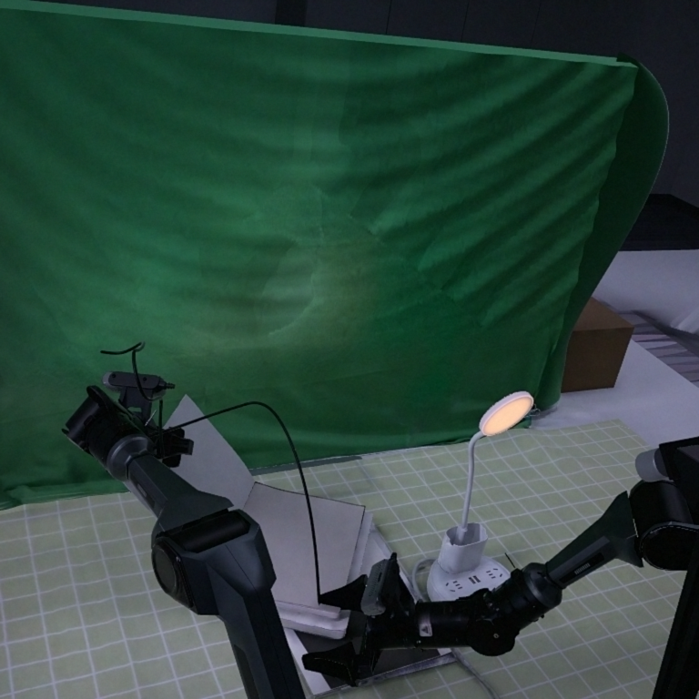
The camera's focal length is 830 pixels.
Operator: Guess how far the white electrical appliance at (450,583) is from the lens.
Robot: 122.2cm or so.
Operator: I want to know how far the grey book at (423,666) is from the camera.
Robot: The grey book at (423,666) sits about 111.4cm away.
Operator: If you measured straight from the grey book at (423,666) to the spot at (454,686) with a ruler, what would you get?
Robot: It comes to 4.7cm.
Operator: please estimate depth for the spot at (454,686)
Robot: That's 109.7cm.
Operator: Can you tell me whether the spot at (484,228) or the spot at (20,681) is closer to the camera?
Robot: The spot at (20,681), I think.
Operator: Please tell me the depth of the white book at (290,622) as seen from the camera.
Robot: Around 112.4cm.
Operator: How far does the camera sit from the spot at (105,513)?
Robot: Approximately 129.1cm.
